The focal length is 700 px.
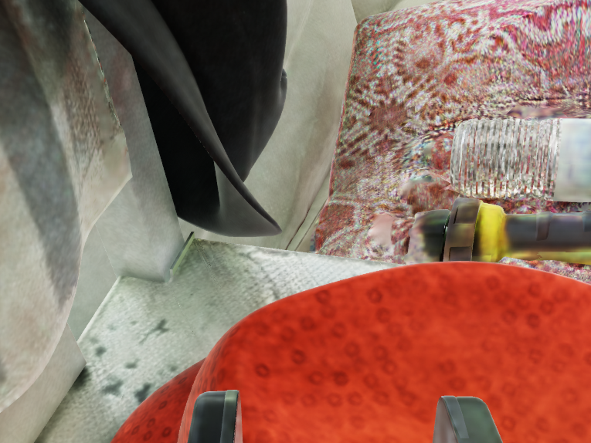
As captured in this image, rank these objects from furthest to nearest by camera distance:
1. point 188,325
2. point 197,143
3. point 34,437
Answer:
1. point 197,143
2. point 188,325
3. point 34,437

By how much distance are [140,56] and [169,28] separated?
40 mm

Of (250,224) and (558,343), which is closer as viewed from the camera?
(558,343)

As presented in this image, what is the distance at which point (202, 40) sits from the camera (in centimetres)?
24.3

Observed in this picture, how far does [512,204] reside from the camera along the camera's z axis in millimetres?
573

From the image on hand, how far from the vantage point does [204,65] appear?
0.812ft

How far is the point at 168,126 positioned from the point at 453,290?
0.22m

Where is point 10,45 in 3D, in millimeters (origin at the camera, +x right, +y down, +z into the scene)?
(-80, -49, 197)

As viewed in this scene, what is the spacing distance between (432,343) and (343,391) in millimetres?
30

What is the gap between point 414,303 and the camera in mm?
203

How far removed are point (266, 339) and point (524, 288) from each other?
0.08 meters

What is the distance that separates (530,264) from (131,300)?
30.4 cm

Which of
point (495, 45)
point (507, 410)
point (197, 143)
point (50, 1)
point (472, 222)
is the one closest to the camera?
point (507, 410)

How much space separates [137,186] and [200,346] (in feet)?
0.27

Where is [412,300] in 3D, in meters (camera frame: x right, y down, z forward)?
(0.034, 0.023, 0.203)

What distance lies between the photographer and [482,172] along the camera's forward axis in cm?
56.2

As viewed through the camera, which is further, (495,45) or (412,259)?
(495,45)

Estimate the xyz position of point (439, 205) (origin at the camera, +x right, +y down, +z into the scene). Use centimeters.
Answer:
(12.2, -1.3, 59.7)

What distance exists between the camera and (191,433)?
9.1 centimetres

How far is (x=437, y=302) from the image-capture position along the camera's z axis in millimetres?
204

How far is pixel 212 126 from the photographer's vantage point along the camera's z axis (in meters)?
0.24

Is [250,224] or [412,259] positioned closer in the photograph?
[250,224]

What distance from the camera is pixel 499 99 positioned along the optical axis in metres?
0.63
